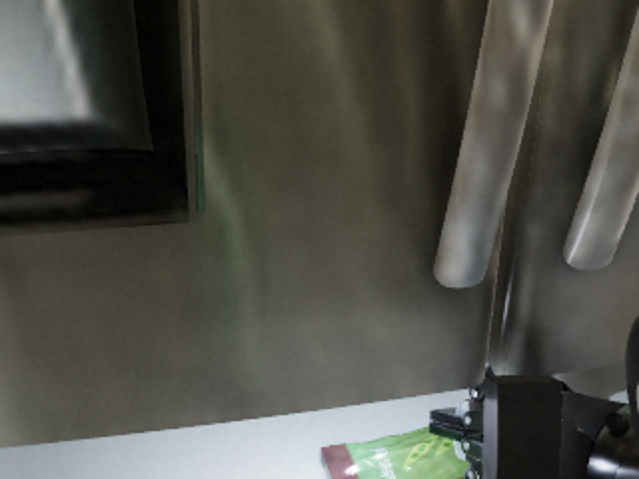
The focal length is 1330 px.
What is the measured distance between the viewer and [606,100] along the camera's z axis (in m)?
0.63

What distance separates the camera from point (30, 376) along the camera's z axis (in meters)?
0.66

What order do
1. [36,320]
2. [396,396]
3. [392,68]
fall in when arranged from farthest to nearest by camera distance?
[396,396] > [36,320] > [392,68]

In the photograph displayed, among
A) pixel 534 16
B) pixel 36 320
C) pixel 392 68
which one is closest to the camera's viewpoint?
pixel 534 16

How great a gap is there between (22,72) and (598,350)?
0.34 meters

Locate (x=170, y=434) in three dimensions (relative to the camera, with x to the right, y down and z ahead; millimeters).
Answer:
(-101, 133, 920)

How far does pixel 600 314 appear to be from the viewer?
714 millimetres

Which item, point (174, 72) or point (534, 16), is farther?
point (174, 72)

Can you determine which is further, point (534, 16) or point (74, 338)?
point (74, 338)

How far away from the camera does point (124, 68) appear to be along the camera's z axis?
2.095 ft

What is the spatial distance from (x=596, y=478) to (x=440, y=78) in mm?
245

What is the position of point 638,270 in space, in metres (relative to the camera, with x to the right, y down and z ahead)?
(0.171, 0.017, 0.701)

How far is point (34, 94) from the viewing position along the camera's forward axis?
641 millimetres

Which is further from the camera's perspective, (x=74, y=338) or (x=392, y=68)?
(x=74, y=338)

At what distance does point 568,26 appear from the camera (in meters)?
0.60

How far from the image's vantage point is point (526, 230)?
0.67 meters

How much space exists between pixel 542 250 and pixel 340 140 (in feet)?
0.44

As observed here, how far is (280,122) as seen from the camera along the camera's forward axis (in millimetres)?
598

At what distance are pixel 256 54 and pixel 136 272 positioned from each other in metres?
0.12

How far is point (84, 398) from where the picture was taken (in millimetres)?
673

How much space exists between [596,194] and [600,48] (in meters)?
0.07

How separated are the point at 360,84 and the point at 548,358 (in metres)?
0.21

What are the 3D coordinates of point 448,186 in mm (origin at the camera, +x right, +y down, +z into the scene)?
(62, -26, 638)
